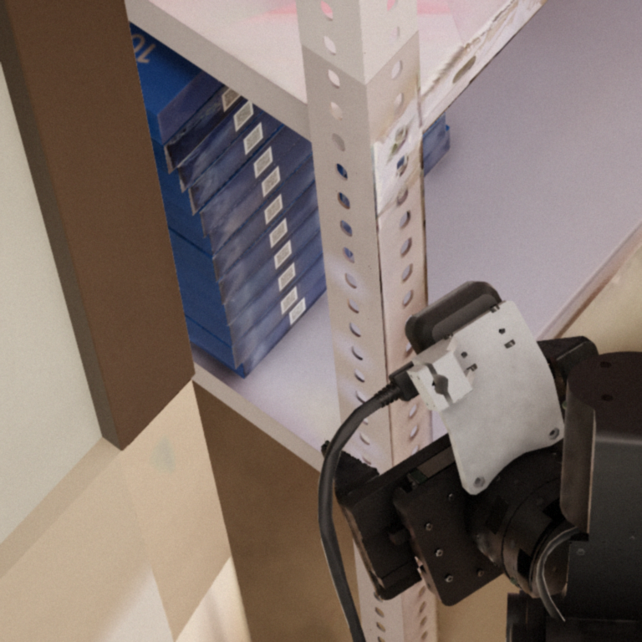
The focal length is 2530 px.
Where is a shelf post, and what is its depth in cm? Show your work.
Position in the image: (368, 120)
Opposite edges: (318, 212), (424, 201)
Size in pixels = sqrt((424 - 318)^2 + (212 - 201)^2) = 107 px
Actual size: about 5.1 cm
Depth = focal length * actual size / size in pixels = 2530 * 5.1 / 107 = 120.6 cm
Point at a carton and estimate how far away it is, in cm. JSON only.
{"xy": [316, 266], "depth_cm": 148.7}
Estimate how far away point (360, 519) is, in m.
1.113
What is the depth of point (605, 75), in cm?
159.8
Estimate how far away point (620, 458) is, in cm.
98.6
